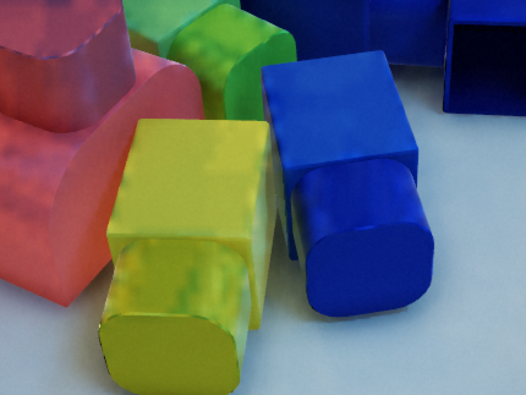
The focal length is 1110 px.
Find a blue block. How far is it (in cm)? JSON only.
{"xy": [354, 199], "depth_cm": 23.7}
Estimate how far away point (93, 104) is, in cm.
24.4
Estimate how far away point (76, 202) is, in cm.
24.8
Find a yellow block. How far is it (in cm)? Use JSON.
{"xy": [200, 321], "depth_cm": 21.8}
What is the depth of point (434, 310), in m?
0.254
